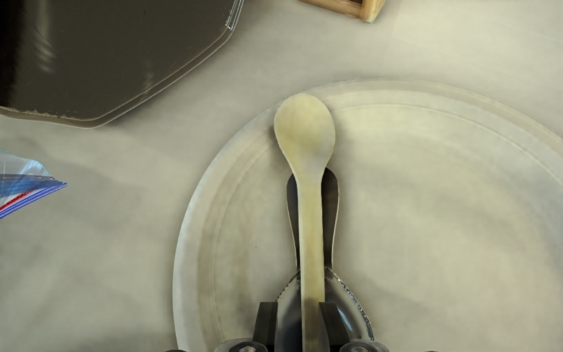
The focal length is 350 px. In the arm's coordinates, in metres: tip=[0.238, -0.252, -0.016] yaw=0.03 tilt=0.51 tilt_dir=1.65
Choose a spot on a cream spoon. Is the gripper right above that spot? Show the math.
Cream spoon: at (298, 136)
Where the gripper would land: (296, 332)
Error right in the picture ≈ 0.004 m
Error up in the picture ≈ 0.104 m
Picture right, in the arm's axes = (cos(yaw), sin(yaw)) = (cos(0.03), sin(0.03)) = (1.000, 0.030)
Picture up, in the arm's axes = (-sin(yaw), cos(yaw)) = (-0.030, 1.000)
Move = error right × picture right + error up × picture up = 0.004 × (1.000, 0.030) + 0.104 × (-0.030, 1.000) = (0.001, 0.104) m
New position = tip + move = (0.238, -0.252) + (0.001, 0.104) = (0.239, -0.148) m
Distance to move = √(0.001² + 0.104²) = 0.104 m
Lined up (within 0.02 m)? 0.104 ≥ 0.02, so no
